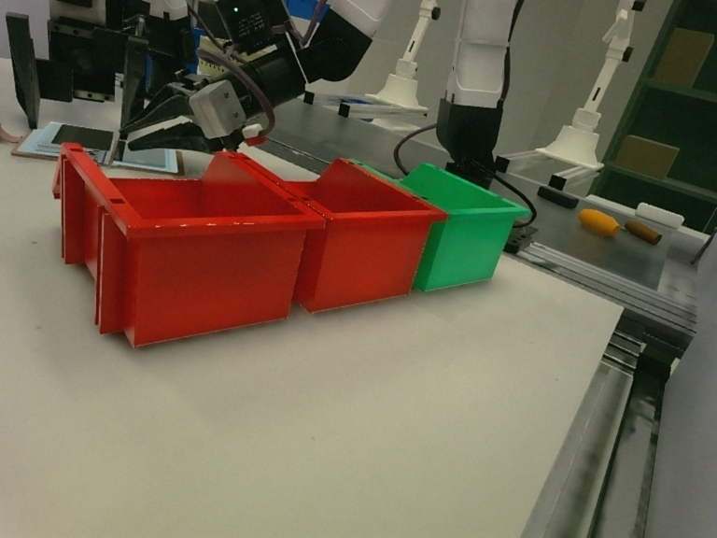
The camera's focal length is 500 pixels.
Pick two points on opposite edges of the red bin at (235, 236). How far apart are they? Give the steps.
Actual span ~ 16.6 cm
Edge pixels: (60, 243), (300, 256)
Span in pixels = sqrt((300 - 60)**2 + (256 - 243)**2) = 240 px
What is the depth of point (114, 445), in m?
0.22
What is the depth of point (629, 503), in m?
0.35
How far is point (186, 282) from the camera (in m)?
0.28
